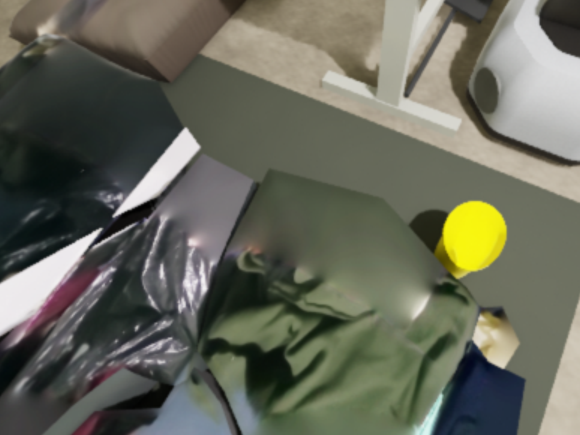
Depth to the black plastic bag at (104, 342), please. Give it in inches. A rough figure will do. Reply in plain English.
The black plastic bag at (104, 342) lies at roughly 31 inches from the camera.
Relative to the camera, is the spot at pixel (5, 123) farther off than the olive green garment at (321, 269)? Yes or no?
Yes.
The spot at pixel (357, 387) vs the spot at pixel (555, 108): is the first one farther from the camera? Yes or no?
No.
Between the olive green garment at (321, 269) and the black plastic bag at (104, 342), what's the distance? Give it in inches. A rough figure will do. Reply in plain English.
The estimated distance from the black plastic bag at (104, 342) to the olive green garment at (321, 269) is 19 inches.
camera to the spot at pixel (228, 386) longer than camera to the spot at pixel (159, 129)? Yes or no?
No.
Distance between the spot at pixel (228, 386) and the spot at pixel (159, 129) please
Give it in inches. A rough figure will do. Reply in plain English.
The spot at pixel (228, 386) and the spot at pixel (159, 129) sit about 28 inches from each other.
